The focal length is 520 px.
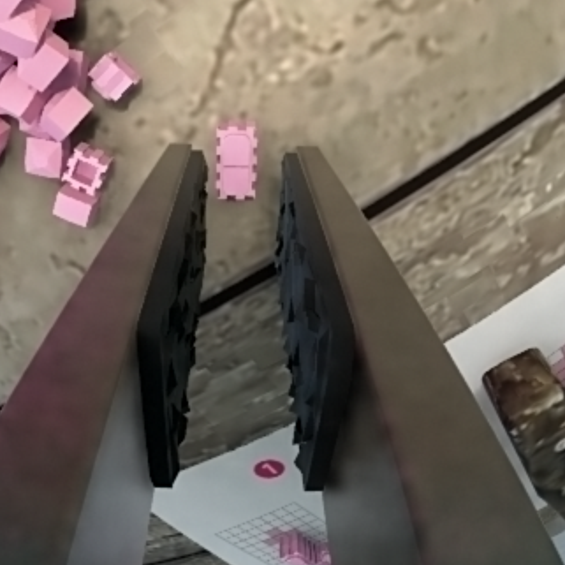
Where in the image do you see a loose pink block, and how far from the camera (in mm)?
(233, 169), 99 mm

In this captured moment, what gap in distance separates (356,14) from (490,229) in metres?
0.060

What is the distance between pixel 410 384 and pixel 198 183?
48 millimetres

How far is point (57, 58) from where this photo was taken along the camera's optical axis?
0.074 m

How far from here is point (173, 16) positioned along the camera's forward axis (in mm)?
89

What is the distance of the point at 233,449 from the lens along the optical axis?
153 mm

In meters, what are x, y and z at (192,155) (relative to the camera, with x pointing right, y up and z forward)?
(-0.014, 0.020, 0.081)

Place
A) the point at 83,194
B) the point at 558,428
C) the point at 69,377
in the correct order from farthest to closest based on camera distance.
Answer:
the point at 558,428
the point at 83,194
the point at 69,377

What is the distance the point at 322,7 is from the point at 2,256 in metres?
0.094

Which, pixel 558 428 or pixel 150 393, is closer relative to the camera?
pixel 150 393

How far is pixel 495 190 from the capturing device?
11.4 centimetres

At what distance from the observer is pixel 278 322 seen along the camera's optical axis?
12.8 cm

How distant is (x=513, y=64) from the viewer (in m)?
0.098

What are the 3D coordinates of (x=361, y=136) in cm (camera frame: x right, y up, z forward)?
(1.7, 3.0, 10.5)

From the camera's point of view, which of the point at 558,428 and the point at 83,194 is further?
the point at 558,428

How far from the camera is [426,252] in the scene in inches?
4.76

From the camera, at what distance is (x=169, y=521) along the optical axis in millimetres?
171

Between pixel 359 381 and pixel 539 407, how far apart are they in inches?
4.15
